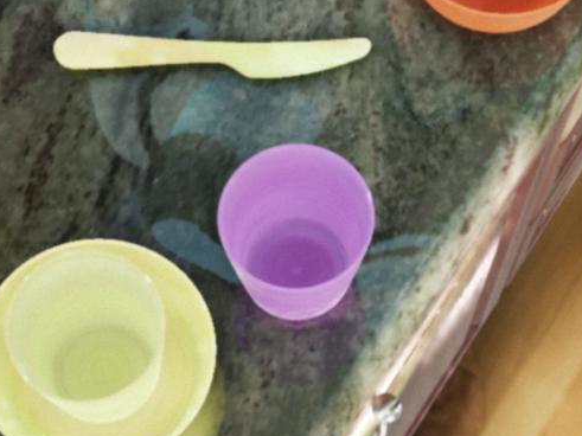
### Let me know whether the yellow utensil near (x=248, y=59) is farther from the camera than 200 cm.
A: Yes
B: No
B

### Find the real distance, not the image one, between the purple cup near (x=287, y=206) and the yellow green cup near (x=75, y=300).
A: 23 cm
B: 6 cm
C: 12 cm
C

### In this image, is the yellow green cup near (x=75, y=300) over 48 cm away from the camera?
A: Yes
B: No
A

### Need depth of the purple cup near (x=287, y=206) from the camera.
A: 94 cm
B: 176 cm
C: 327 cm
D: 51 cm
A

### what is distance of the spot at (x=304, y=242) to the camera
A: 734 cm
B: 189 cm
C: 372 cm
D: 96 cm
D

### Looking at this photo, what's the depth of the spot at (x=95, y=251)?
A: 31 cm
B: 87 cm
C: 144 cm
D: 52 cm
B

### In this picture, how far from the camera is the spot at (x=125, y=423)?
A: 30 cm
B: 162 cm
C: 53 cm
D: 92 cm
D

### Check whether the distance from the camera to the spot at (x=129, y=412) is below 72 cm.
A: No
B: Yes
A

